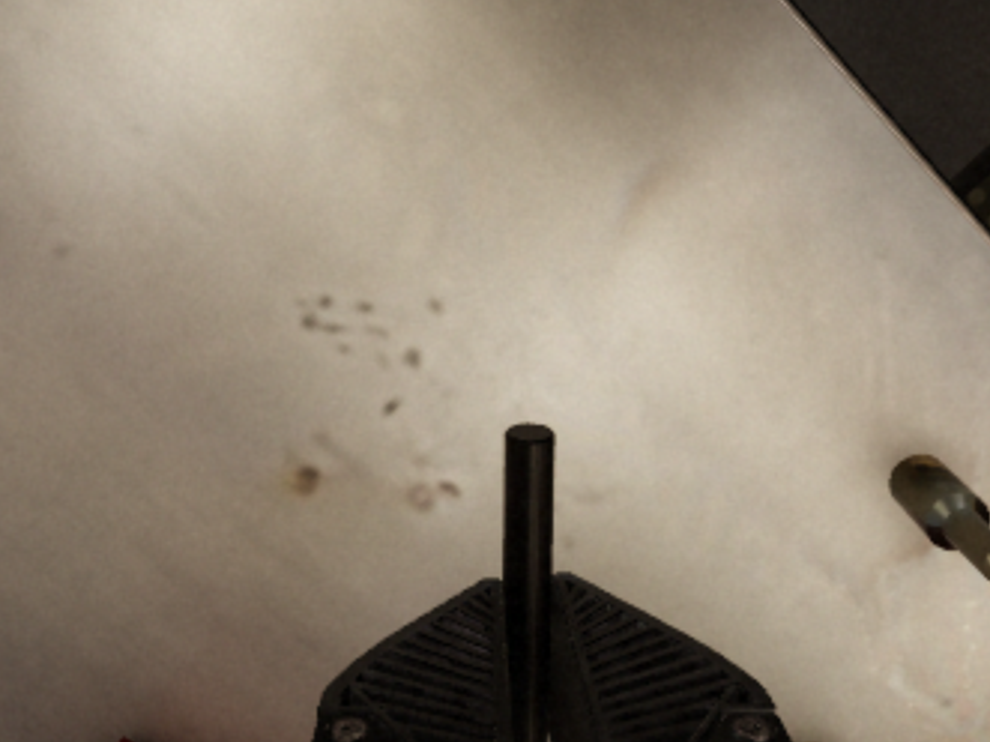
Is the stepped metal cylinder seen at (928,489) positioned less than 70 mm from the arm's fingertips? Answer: no
